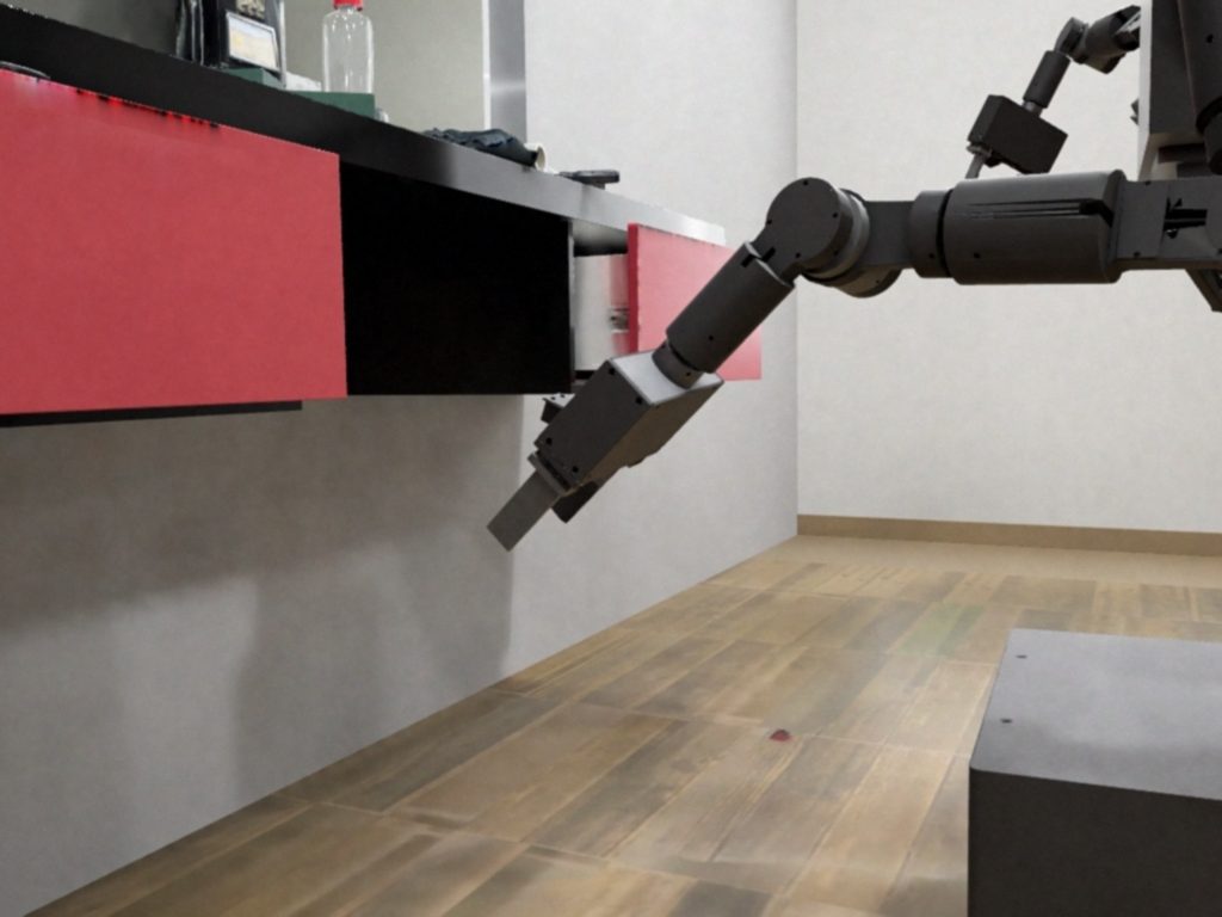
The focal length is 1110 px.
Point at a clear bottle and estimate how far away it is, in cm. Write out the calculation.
Position in the image: (351, 38)
Endpoints: (322, 48), (373, 48)
Size in the image = 373 - 322 = 51 px
Physical size ≈ 7.0 cm
Depth = focal length × physical size / size in the image = 1110 × 7.0 / 51 = 152.4 cm
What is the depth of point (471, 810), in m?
1.669
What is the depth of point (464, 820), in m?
1.629
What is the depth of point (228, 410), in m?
1.063
